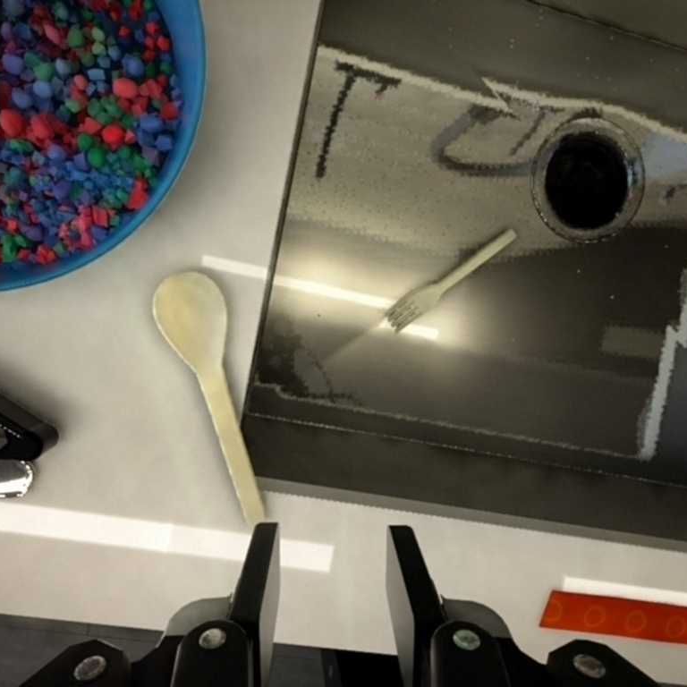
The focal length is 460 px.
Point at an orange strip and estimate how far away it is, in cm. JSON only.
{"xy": [576, 605], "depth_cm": 27.9}
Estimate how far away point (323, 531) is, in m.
0.261
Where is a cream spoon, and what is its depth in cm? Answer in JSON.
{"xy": [188, 324], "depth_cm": 24.0}
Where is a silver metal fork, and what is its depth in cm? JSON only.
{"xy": [8, 474], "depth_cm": 23.6}
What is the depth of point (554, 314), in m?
0.451
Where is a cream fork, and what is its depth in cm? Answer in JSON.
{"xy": [416, 300], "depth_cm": 43.0}
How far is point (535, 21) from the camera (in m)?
0.421
